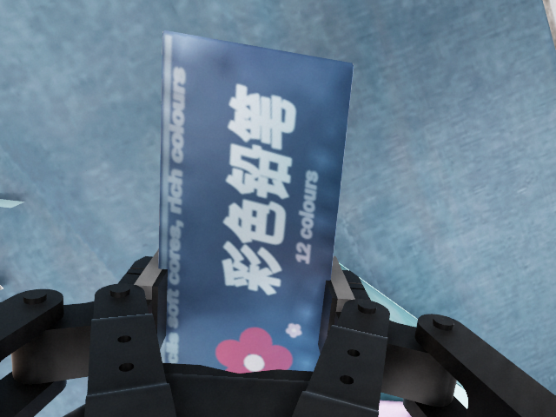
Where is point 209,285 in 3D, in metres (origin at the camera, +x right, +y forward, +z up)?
(-0.021, 0.133, -0.023)

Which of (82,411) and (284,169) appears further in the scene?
(284,169)

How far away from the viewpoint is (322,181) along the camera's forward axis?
126mm

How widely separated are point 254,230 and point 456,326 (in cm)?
6.0

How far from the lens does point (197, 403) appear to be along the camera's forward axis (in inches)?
3.03

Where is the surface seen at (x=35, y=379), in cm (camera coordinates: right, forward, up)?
(-5.7, 10.4, -4.0)

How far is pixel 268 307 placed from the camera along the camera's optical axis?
0.14 metres

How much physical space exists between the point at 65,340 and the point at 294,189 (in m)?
0.07

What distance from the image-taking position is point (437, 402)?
0.11 metres

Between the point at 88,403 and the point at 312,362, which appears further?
the point at 312,362

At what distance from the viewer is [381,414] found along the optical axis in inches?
9.37

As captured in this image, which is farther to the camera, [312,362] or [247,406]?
[312,362]

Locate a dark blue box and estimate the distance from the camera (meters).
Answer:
(227, 270), 0.132 meters

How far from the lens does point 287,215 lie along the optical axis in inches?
5.04

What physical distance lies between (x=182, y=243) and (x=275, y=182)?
0.108 feet

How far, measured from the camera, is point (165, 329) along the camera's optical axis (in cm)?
13.5

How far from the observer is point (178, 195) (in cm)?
12.5

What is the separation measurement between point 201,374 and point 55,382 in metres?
0.04
